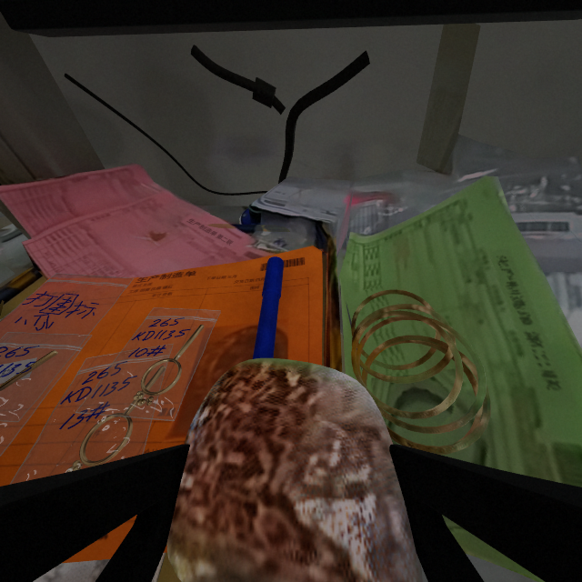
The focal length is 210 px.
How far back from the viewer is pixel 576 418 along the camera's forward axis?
0.300ft

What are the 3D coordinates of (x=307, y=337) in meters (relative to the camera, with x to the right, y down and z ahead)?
(0.011, 0.030, 0.133)

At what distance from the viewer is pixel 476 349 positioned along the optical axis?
128 millimetres

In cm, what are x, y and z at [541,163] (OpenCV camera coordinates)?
(22.4, -11.4, 18.7)

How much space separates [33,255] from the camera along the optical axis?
195 mm

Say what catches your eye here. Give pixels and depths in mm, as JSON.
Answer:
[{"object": "gold bangle", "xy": [459, 375], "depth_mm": 109}]

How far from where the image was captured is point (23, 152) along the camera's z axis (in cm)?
19.5

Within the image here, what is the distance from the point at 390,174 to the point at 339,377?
28.7cm

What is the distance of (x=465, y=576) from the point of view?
4.3 centimetres

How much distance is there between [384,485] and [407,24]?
294 mm

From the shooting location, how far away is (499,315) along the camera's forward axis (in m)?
0.13

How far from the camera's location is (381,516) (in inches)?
2.18

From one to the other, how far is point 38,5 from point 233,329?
0.903 feet

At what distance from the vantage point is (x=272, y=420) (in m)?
0.07

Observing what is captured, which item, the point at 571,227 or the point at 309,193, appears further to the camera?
the point at 309,193

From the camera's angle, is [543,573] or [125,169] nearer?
[543,573]

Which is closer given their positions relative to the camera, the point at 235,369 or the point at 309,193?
the point at 235,369

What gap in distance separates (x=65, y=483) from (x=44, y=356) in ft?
0.45
